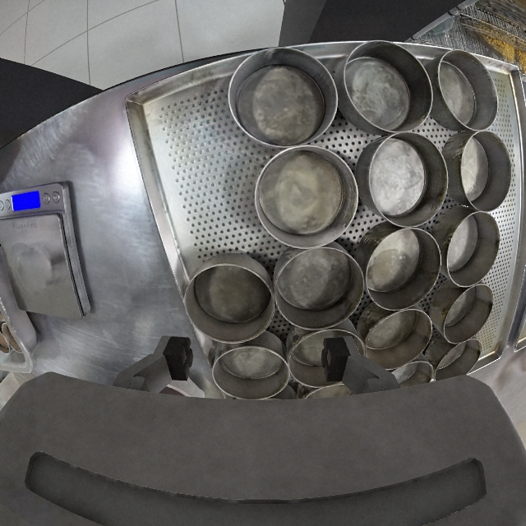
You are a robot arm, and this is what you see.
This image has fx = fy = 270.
<question>The round metal container at (x=316, y=214) - right of the hand or not? Return a boolean.</question>
<answer>True</answer>
<question>The digital scale at (x=40, y=243) - right of the hand or not? Return a boolean.</question>
<answer>False</answer>
<question>The point at (x=179, y=388) - right of the hand or not? Return a boolean.</question>
<answer>False</answer>
<question>The point at (x=119, y=113) - right of the hand or not? Return a boolean.</question>
<answer>False</answer>
<question>The point at (x=66, y=117) - right of the hand or not? Return a boolean.</question>
<answer>False</answer>
<question>Along the gripper's forward direction, how far do the fingertips have left to the round metal container at (x=316, y=214)?</question>
<answer>3.1 in</answer>
<question>For alignment with the digital scale at (x=40, y=243), how much vertical motion in the tool frame does the gripper need?</question>
<answer>Up: 1.6 in</answer>
<question>Find the gripper-frame vertical offset from the pointing axis to the round metal container at (x=316, y=214).</question>
<answer>Up: 2.1 in</answer>
